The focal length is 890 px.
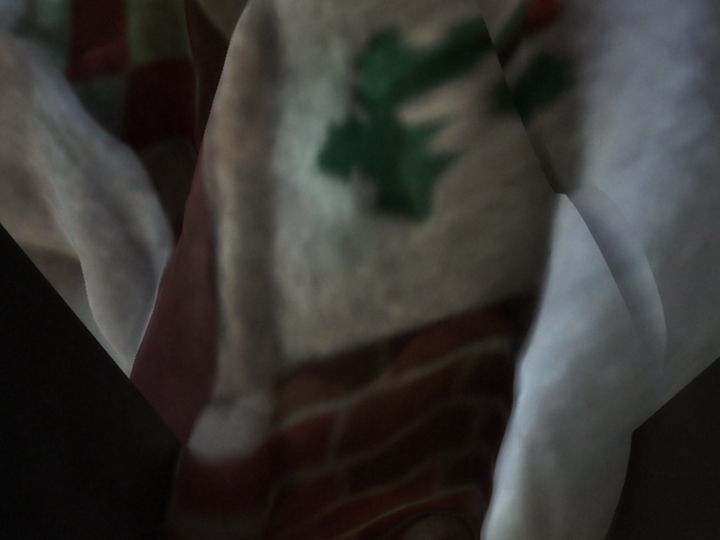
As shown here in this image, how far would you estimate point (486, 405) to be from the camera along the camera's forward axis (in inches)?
3.75

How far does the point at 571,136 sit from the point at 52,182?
0.242 ft

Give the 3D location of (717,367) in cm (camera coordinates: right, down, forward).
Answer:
(2.6, 0.7, 6.6)

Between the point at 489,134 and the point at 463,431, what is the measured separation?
0.032 meters

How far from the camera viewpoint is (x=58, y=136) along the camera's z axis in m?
0.119

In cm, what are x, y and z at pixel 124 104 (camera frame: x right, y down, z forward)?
(-3.2, -2.3, 12.2)

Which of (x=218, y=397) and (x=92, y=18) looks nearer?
(x=218, y=397)

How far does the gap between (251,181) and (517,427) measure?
3.5 cm

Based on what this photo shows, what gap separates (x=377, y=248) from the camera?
8.6 cm

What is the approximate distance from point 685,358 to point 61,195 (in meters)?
0.082

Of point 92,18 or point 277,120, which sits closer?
point 277,120

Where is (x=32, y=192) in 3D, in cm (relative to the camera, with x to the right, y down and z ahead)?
(-4.9, -1.2, 13.3)

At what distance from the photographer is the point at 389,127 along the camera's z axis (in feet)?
0.278

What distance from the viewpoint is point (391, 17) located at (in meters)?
0.083

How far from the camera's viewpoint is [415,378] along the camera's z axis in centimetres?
9.0

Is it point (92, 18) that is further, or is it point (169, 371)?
point (92, 18)

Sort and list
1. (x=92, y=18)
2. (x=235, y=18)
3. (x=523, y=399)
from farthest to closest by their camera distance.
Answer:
(x=92, y=18) > (x=235, y=18) > (x=523, y=399)

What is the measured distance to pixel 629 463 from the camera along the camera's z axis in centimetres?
8.4

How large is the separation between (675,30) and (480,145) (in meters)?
0.021

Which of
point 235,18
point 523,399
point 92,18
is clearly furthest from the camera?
point 92,18

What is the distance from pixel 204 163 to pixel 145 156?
36 mm

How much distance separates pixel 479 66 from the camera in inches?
3.34

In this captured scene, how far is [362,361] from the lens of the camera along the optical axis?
0.289 ft
